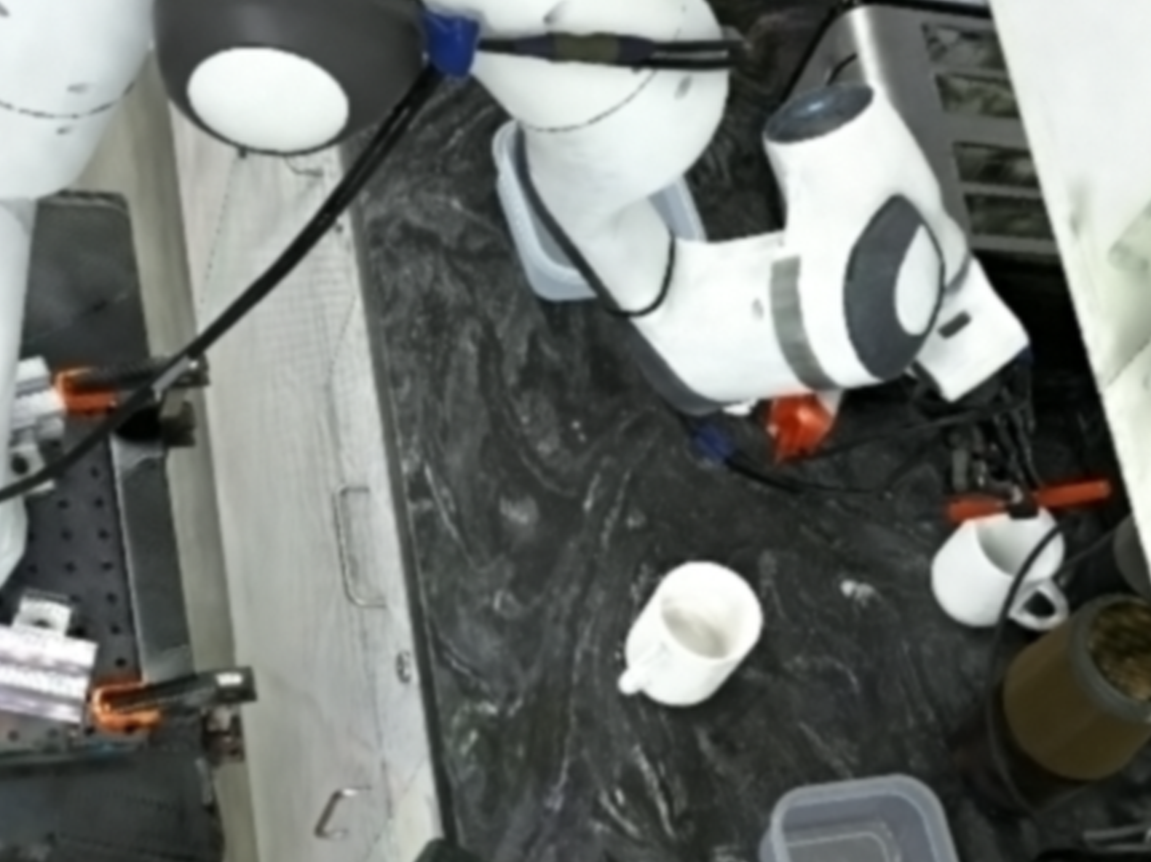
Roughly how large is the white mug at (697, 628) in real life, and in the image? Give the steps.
True size ≈ 11.1 cm
Edges: (651, 698), (735, 573)
Size in the image = √((735 − 651)² + (698 − 573)²) = 151 px
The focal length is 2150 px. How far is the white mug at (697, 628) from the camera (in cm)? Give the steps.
Distance = focal length × true size / size in the image = 2150 × 11.1 / 151 = 158.0 cm
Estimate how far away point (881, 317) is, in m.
1.225
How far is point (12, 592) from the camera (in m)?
1.513
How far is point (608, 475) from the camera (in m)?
1.640
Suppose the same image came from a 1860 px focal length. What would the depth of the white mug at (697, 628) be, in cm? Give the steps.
Distance = focal length × true size / size in the image = 1860 × 11.1 / 151 = 136.7 cm
